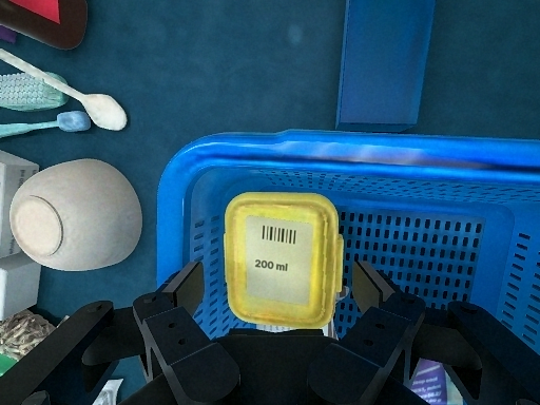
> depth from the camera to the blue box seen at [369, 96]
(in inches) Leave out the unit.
6.6
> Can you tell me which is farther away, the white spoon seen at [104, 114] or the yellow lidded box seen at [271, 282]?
white spoon
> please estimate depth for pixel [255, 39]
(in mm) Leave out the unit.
214
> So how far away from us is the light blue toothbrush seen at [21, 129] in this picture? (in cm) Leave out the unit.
25.8
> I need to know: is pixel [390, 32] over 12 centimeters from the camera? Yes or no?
Yes.
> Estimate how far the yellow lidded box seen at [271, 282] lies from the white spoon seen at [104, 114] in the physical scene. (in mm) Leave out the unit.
232
